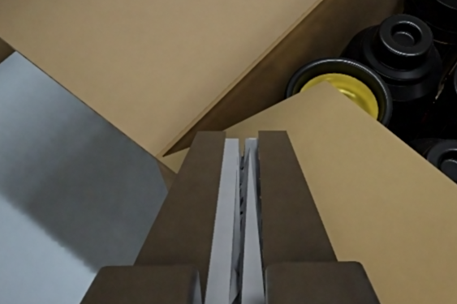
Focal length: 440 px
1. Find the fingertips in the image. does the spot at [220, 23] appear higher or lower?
higher
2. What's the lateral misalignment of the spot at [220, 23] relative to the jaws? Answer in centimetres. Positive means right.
-0.7
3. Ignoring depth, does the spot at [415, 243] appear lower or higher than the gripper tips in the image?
lower
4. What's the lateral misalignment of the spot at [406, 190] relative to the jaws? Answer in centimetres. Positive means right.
+3.7
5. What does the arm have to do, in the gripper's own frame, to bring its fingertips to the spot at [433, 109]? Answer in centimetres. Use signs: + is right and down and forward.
(+6.7, +1.9, +9.0)
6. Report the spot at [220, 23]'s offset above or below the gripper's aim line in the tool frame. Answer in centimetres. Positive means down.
-1.4
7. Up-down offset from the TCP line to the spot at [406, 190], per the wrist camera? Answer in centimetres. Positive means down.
+1.6
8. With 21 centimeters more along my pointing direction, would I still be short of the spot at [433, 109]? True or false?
false
